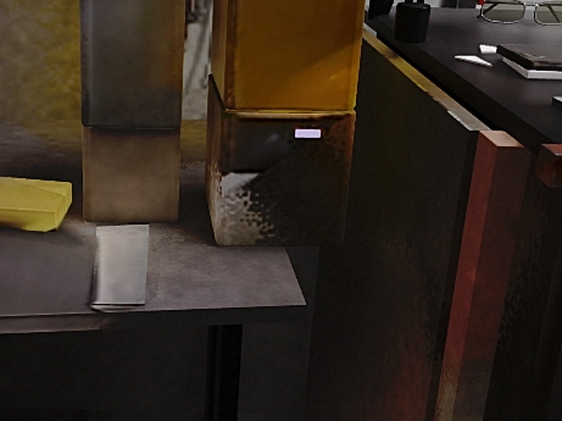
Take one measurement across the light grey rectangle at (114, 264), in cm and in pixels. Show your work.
True span: about 5.4 cm
Edges: (94, 263), (146, 266)
Apparent span = sqrt((146 - 94)^2 + (266 - 263)^2) = 52 px
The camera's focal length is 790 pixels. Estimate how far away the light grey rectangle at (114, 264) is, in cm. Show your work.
Depth = focal length * true span / apparent span = 790 * 5.4 / 52 = 82.0 cm
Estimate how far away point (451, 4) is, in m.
1.257
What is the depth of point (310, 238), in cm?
85.8
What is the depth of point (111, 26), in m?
0.816
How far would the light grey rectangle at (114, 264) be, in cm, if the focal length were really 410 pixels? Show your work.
Depth = focal length * true span / apparent span = 410 * 5.4 / 52 = 42.6 cm
